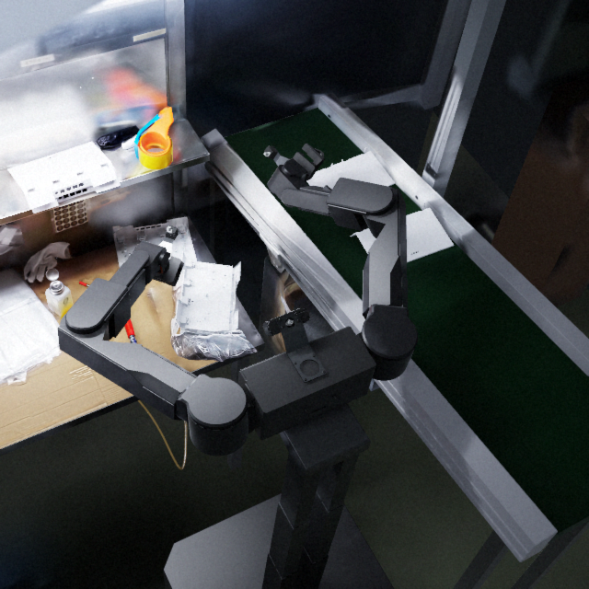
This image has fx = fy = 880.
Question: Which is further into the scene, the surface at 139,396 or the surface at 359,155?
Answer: the surface at 359,155

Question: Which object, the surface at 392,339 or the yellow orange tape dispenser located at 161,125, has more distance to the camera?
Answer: the yellow orange tape dispenser located at 161,125

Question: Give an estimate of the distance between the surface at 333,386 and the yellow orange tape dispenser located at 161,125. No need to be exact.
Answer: 3ft

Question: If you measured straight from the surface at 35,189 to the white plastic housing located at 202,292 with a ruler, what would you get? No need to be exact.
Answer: 2ft

